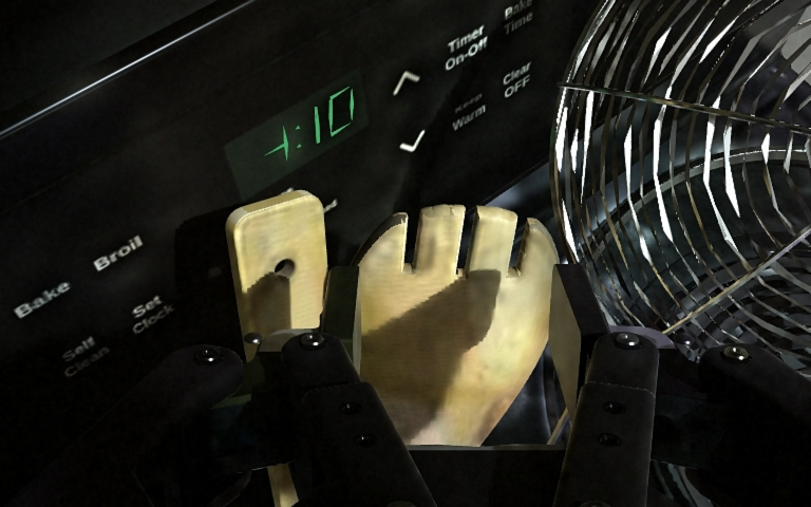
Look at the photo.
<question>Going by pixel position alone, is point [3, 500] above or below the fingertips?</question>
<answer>Below</answer>
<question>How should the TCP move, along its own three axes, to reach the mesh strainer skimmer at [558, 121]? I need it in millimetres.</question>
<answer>Right: 32 mm, then up: 27 mm, then forward: 62 mm</answer>
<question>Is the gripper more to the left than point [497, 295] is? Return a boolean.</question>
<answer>True</answer>
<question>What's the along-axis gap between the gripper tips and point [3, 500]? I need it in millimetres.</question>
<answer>38 mm</answer>
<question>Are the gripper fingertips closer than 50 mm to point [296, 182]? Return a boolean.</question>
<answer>False</answer>
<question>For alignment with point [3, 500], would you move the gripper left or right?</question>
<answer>Left</answer>
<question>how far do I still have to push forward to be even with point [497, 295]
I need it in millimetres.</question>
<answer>23 mm</answer>
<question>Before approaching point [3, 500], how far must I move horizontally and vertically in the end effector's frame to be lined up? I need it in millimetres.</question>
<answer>Left: 137 mm, then down: 87 mm</answer>
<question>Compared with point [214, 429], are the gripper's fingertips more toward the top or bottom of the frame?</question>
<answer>Top</answer>
